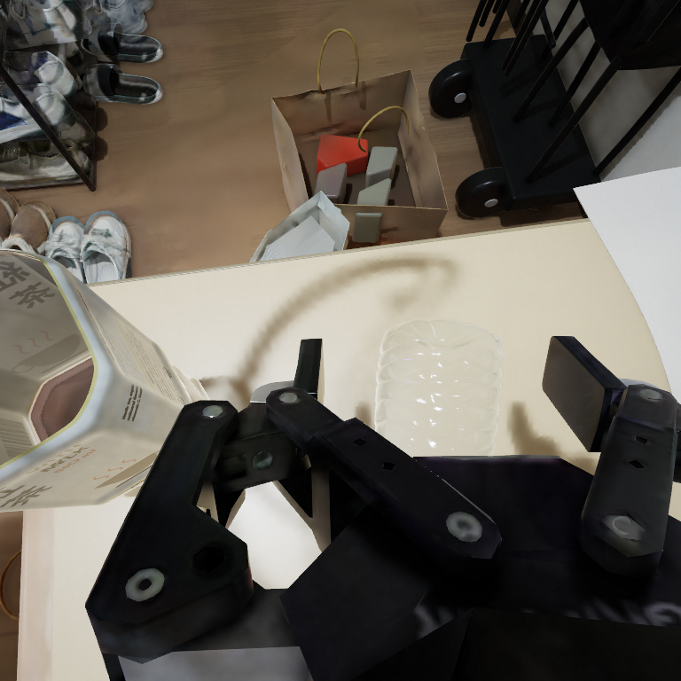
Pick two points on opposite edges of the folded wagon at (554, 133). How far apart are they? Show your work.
True size ≈ 42.7 cm
Endpoints: (554, 30), (554, 206)
Size in the image = 206 - 30 = 176 px
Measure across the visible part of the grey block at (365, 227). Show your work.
True size ≈ 5.0 cm
Endpoints: (354, 227), (380, 227)
Size in the image = 380 - 354 = 26 px
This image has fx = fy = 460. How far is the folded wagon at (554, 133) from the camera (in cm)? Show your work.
Distance from the camera = focal length × true size / size in the image = 460 × 42.7 / 176 = 111.6 cm
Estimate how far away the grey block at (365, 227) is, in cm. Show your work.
Distance from the camera = focal length × true size / size in the image = 460 × 5.0 / 26 = 88.5 cm
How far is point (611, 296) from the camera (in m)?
0.303
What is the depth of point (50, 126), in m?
1.025
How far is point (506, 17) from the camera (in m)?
1.417
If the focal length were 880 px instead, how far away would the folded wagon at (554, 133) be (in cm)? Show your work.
Distance from the camera = focal length × true size / size in the image = 880 × 42.7 / 176 = 213.5 cm
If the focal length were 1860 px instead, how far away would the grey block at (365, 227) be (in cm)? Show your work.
Distance from the camera = focal length × true size / size in the image = 1860 × 5.0 / 26 = 357.7 cm
